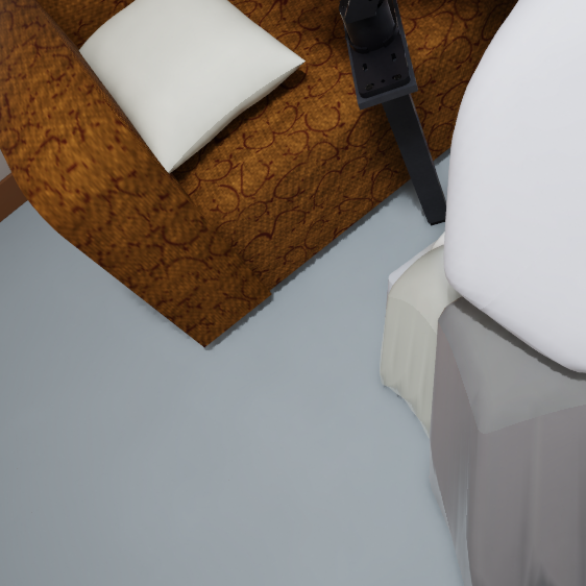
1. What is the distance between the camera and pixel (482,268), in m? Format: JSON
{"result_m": 0.819}
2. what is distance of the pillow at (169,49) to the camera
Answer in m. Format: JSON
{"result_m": 1.166}
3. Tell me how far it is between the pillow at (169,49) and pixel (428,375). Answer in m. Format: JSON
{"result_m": 0.695}
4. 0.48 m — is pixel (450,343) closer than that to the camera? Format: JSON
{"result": false}
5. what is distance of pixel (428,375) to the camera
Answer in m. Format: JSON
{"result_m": 1.075}
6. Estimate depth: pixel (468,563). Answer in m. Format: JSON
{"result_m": 0.987}
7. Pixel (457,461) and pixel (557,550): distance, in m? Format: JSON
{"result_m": 0.174}
